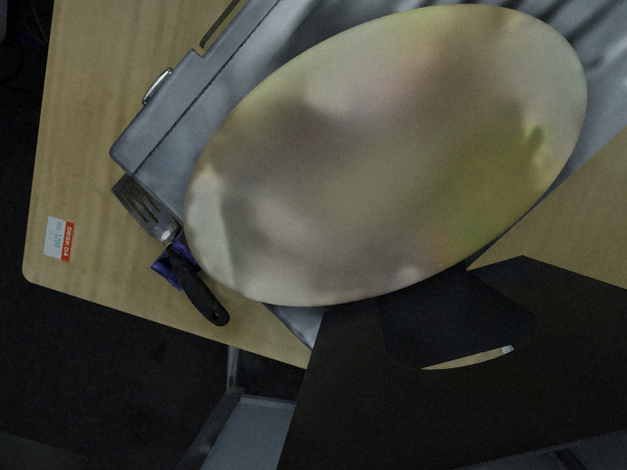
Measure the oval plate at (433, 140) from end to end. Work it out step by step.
Real size ≈ 21.2 cm
Edge pixels: (190, 251), (578, 57)
Size in the image = √((578 − 190)² + (251 − 57)²) = 434 px
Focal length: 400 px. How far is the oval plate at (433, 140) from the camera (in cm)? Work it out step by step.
Depth = focal length × real size ÷ size in the image = 400 × 21.2 ÷ 434 = 19.5 cm
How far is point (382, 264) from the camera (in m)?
0.21
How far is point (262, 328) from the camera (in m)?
0.51
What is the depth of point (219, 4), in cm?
43.9
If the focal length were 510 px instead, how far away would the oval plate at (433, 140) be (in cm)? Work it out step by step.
Depth = focal length × real size ÷ size in the image = 510 × 21.2 ÷ 434 = 24.9 cm
